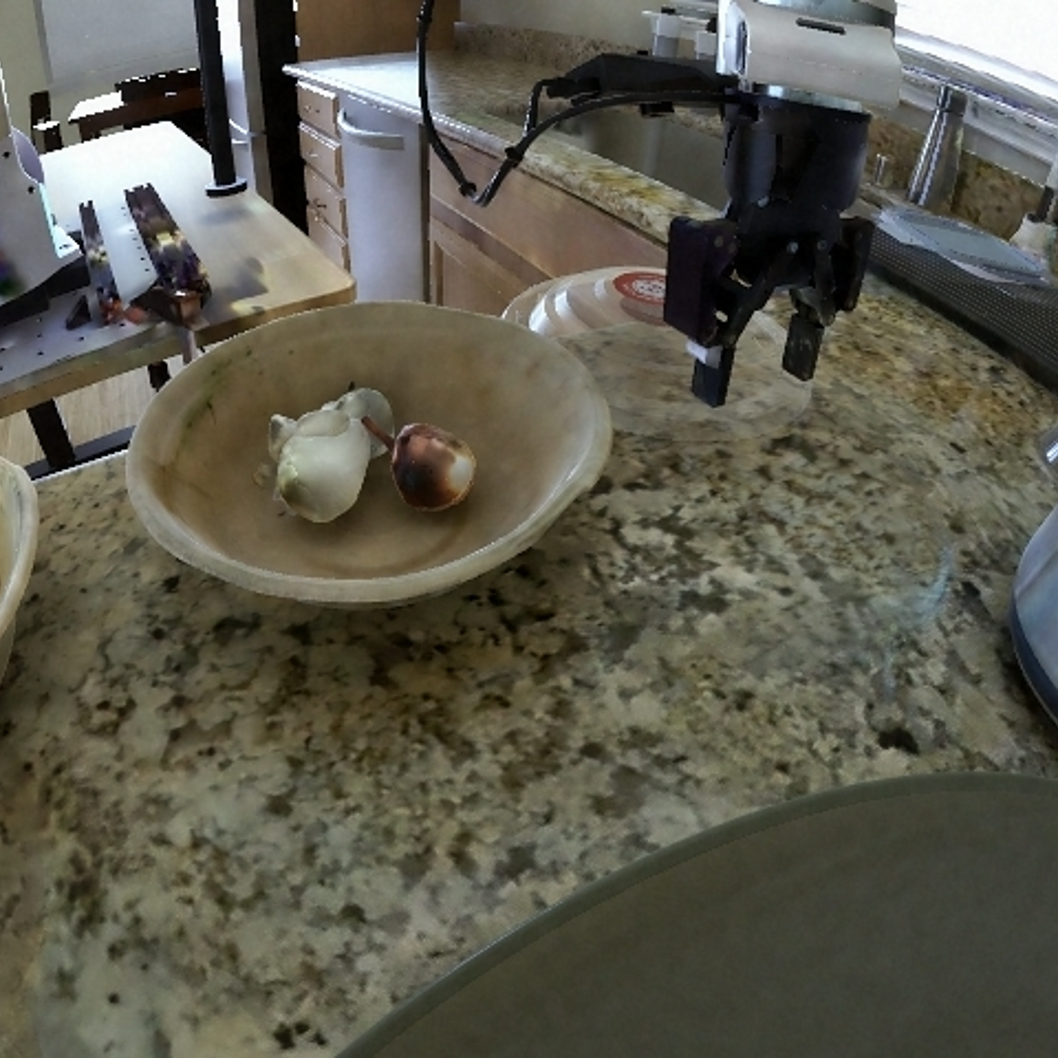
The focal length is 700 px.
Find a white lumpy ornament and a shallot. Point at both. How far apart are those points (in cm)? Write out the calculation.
White lumpy ornament: pixel (327, 470), depth ≈ 29.1 cm
Shallot: pixel (424, 470), depth ≈ 30.2 cm
Difference across the image ≈ 4.1 cm
Depth difference = 30.2 − 29.1 = 1.1 cm
Total distance = √(difference across the image² + depth difference²) = √(4.1² + 1.1²) = 4.2 cm
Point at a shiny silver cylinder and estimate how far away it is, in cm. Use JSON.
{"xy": [929, 168], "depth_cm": 80.2}
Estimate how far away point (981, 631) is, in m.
0.273
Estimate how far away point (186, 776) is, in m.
0.226
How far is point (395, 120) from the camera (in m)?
1.280
